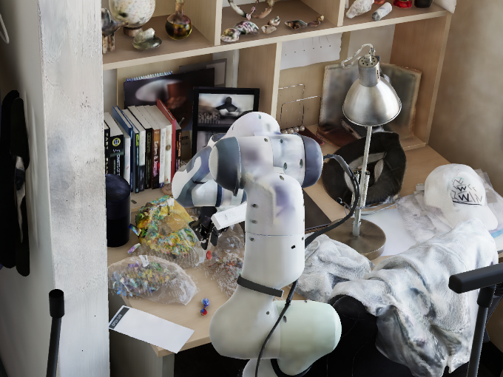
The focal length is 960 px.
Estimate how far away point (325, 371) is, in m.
2.487
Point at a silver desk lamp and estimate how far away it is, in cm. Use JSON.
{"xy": [375, 92], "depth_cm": 239.7}
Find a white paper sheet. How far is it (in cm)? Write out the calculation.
Location: (163, 337)
Opposite edges: (114, 315), (186, 342)
Span in the image = sqrt((186 - 114)^2 + (342 - 315)^2) = 77 px
True span ≈ 20.1 cm
Depth = focal length * true span / span in the image = 960 * 20.1 / 77 = 250.6 cm
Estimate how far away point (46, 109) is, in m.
1.940
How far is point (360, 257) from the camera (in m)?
2.532
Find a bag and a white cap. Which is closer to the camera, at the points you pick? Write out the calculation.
Bag: pixel (138, 270), depth ≈ 246.4 cm
White cap: pixel (458, 204), depth ≈ 280.0 cm
Depths: 246.4 < 280.0
Closer: bag
